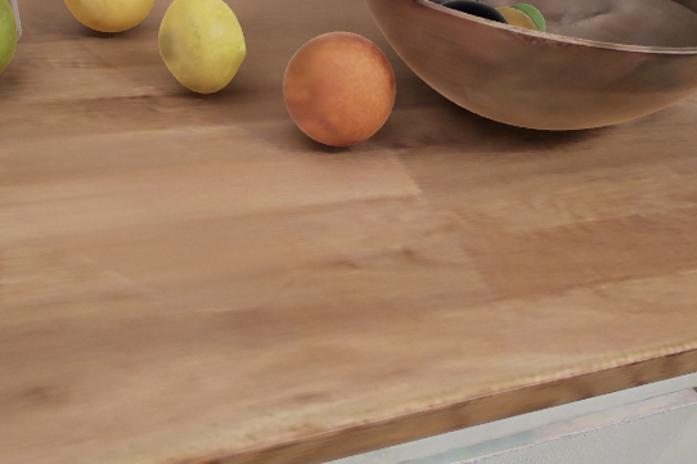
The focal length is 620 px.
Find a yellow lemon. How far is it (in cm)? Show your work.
Position in the image: (208, 50)
Endpoints: (168, 9), (233, 74)
Size in pixels = √((233 - 168)² + (74 - 9)²) = 92 px
Physical size ≈ 6.7 cm
Depth = focal length × physical size / size in pixels = 620 × 6.7 / 92 = 45.2 cm
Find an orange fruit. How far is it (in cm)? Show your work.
Position in the image: (328, 107)
Endpoints: (299, 48), (379, 128)
Size in pixels = √((379 - 299)² + (128 - 48)²) = 113 px
Physical size ≈ 7.6 cm
Depth = focal length × physical size / size in pixels = 620 × 7.6 / 113 = 41.7 cm
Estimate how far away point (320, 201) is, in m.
0.393
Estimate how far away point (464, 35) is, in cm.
37.2
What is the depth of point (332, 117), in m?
0.402
